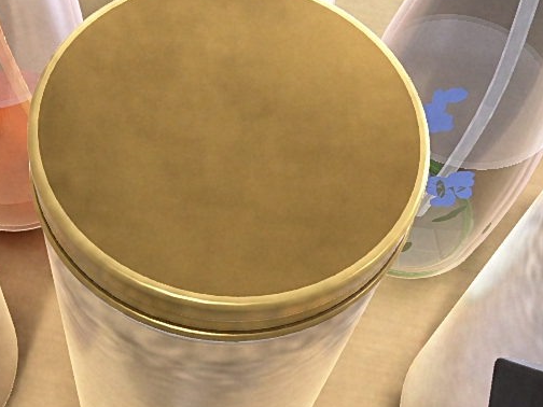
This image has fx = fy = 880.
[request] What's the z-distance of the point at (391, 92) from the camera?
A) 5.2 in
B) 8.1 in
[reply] B)
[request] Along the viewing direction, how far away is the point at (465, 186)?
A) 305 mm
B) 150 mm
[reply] A)
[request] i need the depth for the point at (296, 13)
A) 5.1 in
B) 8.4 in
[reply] B)
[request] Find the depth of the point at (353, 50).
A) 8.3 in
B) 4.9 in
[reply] A)
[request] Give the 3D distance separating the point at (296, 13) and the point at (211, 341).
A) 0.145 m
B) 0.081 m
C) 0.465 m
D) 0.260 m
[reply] B)
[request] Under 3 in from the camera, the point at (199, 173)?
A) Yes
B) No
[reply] B)
